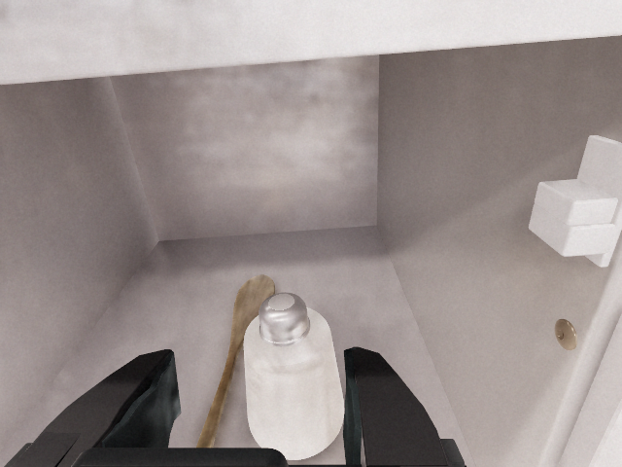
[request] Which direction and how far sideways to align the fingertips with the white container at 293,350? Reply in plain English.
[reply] It's 1.0 centimeters to the right.
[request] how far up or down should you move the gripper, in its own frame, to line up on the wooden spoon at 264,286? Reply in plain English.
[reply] The gripper's vertical error to the wooden spoon at 264,286, expressed in its own frame, is 4.4 centimeters down.
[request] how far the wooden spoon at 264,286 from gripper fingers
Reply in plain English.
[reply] It's 17.5 centimeters.
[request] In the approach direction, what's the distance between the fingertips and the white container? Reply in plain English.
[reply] 3.4 centimeters ahead.
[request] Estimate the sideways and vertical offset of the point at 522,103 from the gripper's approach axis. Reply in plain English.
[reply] To center the point at 522,103 on the tool axis, the gripper moves 8.0 centimeters to the right and 8.3 centimeters up.
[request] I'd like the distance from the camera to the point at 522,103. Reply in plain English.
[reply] Around 10.8 centimeters.
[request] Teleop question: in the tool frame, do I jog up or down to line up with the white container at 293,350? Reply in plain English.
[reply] In the end effector's frame, the vertical direction toward the white container at 293,350 is down.
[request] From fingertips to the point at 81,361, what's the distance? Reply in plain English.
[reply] The fingertips are 18.4 centimeters from the point at 81,361.
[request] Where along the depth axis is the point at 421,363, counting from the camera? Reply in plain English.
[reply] Looks like 21.5 centimeters.
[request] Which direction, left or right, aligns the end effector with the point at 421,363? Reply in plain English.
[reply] Right, that's it.
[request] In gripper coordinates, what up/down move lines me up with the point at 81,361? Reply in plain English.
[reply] The TCP, moving up or down in the end effector's frame to center on the point at 81,361, needs to go 6.9 centimeters down.
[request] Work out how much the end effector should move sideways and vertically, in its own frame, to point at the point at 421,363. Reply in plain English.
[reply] The alignment correction needed for the point at 421,363 in gripper coordinates is 8.3 centimeters to the right and 5.8 centimeters down.
